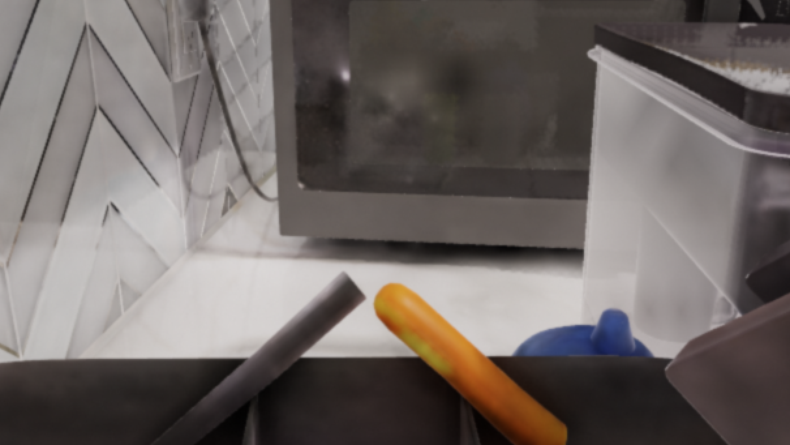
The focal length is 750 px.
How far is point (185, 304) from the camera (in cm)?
69.7
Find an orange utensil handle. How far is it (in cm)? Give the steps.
Position in the image: (437, 330)
Edges: (455, 388), (484, 356)
Size in the image = √((484 − 455)² + (388 − 356)²) = 43 px
True size ≈ 1.5 cm
Depth = focal length × true size / size in the image = 750 × 1.5 / 43 = 26.2 cm
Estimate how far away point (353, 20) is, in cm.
71.4
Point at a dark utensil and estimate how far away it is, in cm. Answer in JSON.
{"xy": [183, 432], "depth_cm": 25.8}
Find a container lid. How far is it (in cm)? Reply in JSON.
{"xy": [731, 77], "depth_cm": 26.5}
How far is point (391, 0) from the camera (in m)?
0.703
